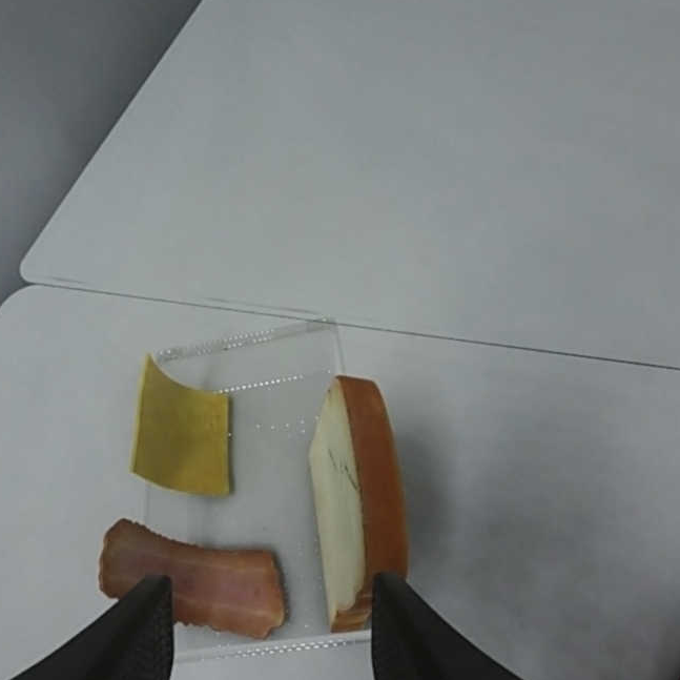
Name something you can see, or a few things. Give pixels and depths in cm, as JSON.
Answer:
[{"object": "bacon slice", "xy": [211, 583], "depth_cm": 29.7}, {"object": "yellow cheese slice", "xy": [186, 434], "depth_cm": 33.8}, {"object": "bread slice", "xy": [341, 441], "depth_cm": 22.8}]

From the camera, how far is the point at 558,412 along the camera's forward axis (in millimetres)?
342

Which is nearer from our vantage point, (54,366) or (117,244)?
(54,366)

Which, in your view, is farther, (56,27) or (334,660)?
(56,27)

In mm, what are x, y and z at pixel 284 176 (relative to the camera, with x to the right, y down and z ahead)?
(-60, -166, 512)

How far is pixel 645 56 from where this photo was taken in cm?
52.7

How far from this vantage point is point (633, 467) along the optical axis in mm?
317

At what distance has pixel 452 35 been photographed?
600 millimetres

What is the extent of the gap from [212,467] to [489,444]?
0.188 meters

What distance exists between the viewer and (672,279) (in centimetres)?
38.6

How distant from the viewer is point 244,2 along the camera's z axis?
734 mm

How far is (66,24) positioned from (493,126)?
0.467 meters

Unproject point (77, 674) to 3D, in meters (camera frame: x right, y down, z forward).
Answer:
(-0.040, 0.051, 0.069)

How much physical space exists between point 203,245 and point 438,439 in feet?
0.945

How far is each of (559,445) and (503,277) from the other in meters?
0.139

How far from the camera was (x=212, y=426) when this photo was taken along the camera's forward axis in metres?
0.355

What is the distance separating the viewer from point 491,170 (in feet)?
1.551

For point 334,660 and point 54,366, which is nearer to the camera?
point 334,660
